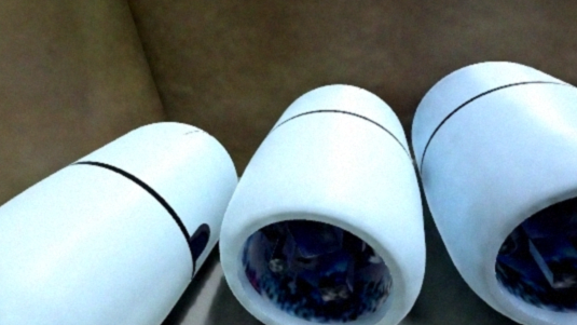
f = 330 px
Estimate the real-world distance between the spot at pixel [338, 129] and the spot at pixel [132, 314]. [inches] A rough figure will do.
3 inches
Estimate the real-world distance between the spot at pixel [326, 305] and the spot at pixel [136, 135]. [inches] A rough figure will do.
4 inches
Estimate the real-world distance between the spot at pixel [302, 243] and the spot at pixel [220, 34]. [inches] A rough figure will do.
6 inches
